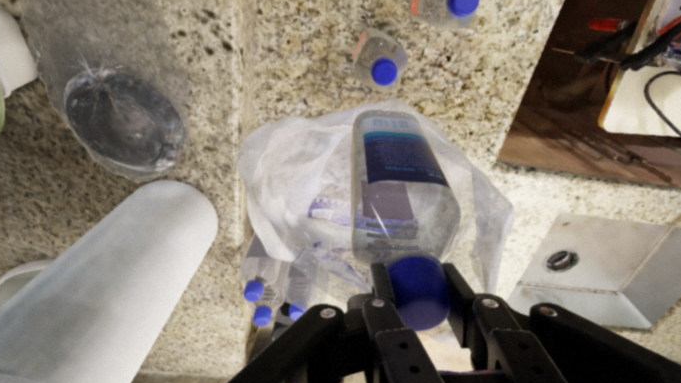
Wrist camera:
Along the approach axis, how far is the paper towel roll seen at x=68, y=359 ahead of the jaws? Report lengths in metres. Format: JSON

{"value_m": 0.098}

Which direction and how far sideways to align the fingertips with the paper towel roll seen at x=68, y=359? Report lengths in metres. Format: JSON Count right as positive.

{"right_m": -0.269}

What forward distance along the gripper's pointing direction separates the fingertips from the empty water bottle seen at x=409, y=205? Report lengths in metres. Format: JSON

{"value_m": 0.006}

